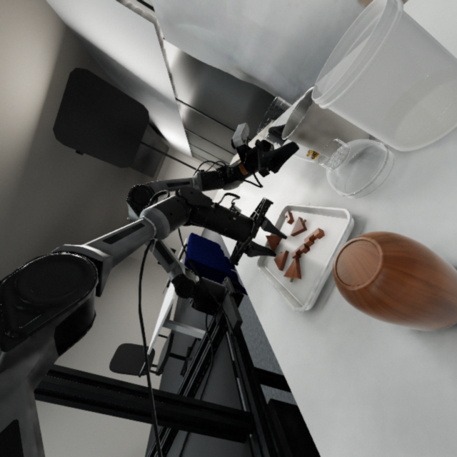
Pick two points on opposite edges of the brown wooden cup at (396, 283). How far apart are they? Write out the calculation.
True size ≈ 7.0 cm
Endpoints: (388, 323), (407, 236)
Size in the image = √((407 − 388)² + (323 − 236)²) = 89 px
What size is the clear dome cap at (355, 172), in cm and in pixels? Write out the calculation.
True size ≈ 8.3 cm
Endpoints: (355, 198), (356, 140)
Size in the image = √((356 − 355)² + (198 − 140)²) = 58 px
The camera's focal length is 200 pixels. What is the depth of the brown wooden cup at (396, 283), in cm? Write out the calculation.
Distance from the camera = focal length × true size ÷ size in the image = 200 × 7.0 ÷ 89 = 15.7 cm
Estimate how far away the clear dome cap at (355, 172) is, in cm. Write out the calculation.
Distance from the camera = focal length × true size ÷ size in the image = 200 × 8.3 ÷ 58 = 28.6 cm
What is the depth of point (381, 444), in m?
0.172
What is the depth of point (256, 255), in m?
0.455
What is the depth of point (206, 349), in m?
0.645
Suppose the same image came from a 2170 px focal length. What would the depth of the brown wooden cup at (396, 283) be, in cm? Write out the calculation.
Distance from the camera = focal length × true size ÷ size in the image = 2170 × 7.0 ÷ 89 = 170.7 cm
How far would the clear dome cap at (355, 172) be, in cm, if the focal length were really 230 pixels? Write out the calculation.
Distance from the camera = focal length × true size ÷ size in the image = 230 × 8.3 ÷ 58 = 32.9 cm
